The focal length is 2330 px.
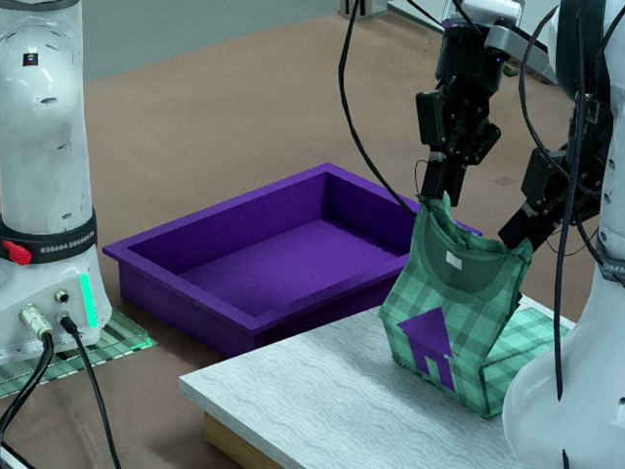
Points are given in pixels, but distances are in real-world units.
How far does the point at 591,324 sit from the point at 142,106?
5.660 ft

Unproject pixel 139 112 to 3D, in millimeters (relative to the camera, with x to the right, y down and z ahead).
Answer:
(-265, -186, 3561)

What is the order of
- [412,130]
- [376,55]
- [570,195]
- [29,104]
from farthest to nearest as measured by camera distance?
[376,55], [412,130], [29,104], [570,195]

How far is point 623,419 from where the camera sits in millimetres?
1960

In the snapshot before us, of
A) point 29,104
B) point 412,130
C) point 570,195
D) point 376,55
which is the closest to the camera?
point 570,195

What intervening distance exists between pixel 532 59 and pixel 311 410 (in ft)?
1.51

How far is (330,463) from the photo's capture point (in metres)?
2.48

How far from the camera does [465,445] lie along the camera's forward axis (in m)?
2.51

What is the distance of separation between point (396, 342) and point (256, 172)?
761 millimetres

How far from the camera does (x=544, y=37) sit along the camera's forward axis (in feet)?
12.55

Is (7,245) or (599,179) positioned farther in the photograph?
(7,245)

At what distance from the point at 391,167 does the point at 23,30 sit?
779 mm

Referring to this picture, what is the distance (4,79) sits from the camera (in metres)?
2.66

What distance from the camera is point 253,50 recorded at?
378.1 centimetres

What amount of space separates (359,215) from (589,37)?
1.25m

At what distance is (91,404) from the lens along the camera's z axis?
109.24 inches

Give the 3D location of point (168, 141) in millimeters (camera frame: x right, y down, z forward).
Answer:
(-214, -138, 3463)

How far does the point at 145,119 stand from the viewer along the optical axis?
353.7 centimetres

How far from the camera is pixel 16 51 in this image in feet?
8.83

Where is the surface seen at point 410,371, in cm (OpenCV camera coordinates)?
(11.2, 15.6, 265.6)

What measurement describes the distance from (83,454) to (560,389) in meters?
0.85

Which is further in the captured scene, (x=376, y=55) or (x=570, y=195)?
(x=376, y=55)

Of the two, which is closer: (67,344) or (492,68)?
(492,68)
